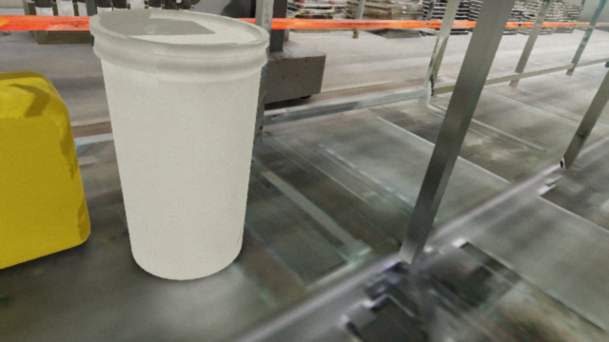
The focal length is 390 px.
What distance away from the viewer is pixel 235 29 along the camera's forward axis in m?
0.83

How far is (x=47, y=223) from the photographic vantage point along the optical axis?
0.82 meters

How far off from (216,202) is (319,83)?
48.59 inches

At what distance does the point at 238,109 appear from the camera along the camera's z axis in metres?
0.72

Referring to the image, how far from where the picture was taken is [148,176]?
0.73m

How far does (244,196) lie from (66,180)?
0.37 metres

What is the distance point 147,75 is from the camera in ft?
2.06

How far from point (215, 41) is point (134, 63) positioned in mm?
163

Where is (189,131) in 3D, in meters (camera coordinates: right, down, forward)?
(-0.202, -0.070, 0.684)

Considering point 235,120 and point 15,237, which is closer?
point 235,120

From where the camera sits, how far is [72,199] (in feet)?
2.74

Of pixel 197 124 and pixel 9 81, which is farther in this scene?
pixel 9 81

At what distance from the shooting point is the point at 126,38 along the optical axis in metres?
0.60

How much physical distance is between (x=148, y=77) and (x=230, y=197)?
29.5 cm

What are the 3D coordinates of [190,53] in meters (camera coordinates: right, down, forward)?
(-0.178, -0.184, 0.607)

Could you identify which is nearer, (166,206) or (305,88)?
(166,206)

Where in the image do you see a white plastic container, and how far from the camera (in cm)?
[177,124], 67.3 cm

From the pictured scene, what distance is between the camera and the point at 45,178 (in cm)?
78.0
